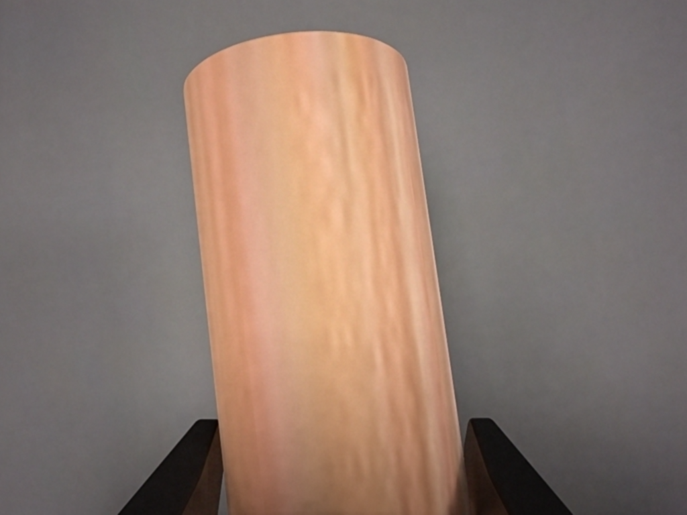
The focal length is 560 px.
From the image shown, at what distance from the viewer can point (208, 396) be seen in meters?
0.181

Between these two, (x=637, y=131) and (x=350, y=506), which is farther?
(x=637, y=131)

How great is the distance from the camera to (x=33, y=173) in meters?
0.177

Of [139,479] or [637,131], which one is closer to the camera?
[139,479]

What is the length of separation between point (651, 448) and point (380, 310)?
0.168m

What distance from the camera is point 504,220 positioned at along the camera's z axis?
19.7 cm

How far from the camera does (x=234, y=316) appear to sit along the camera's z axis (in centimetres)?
8.9

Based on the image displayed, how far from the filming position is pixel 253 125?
8.8 centimetres

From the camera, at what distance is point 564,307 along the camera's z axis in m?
0.198

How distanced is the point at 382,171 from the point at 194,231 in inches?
4.24

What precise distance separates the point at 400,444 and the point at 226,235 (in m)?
0.043

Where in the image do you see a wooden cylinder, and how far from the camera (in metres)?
(361, 251), 0.086 metres

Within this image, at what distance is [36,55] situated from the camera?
17.8 cm

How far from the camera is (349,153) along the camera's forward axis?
88 mm

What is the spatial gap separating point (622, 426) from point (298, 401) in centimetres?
16.3

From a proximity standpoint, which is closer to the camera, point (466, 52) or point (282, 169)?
point (282, 169)

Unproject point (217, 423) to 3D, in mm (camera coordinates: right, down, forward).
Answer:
(-23, 30, 101)

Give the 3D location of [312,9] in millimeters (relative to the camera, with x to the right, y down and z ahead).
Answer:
(-10, -85, 190)
